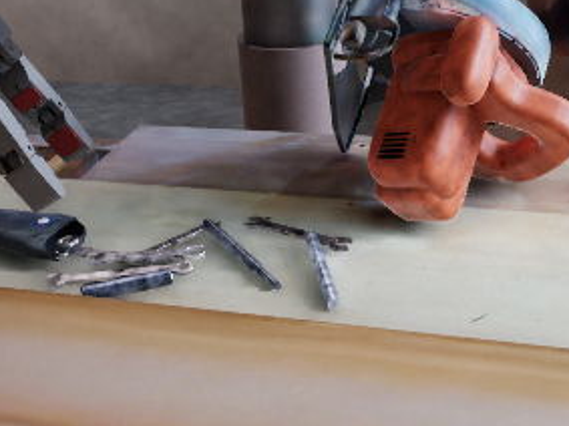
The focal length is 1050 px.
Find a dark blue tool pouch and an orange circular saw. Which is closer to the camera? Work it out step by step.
Dark blue tool pouch: pixel (37, 230), depth ~ 111.6 cm
Orange circular saw: pixel (469, 55), depth ~ 95.5 cm
Comparison: 95.5 < 111.6
Answer: orange circular saw
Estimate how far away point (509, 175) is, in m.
1.151
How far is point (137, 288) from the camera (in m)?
1.026
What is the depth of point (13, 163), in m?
1.026
